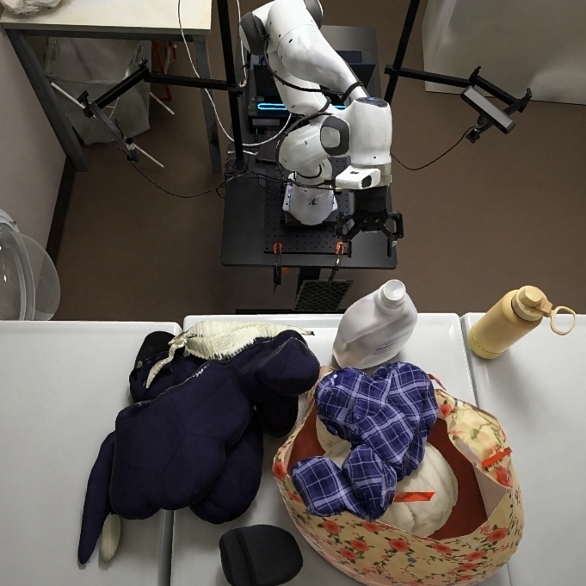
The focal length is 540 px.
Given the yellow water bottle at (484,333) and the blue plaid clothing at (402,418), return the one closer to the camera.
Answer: blue plaid clothing
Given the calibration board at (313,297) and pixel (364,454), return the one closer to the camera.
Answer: pixel (364,454)
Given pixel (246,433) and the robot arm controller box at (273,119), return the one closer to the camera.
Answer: pixel (246,433)
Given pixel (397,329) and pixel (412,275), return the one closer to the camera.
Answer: pixel (397,329)
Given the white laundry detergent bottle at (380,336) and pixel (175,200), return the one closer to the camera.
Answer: white laundry detergent bottle at (380,336)
